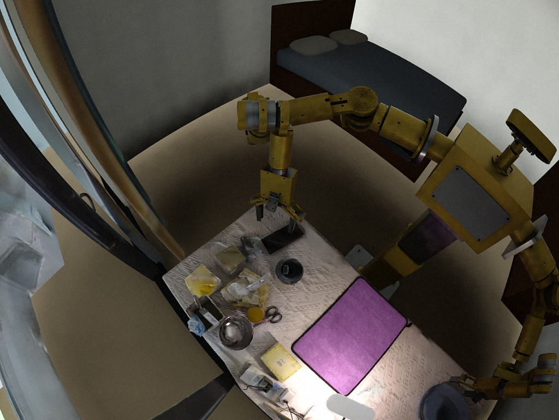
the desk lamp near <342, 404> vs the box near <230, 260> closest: the desk lamp
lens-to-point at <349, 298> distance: 88.3 cm
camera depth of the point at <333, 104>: 67.1 cm
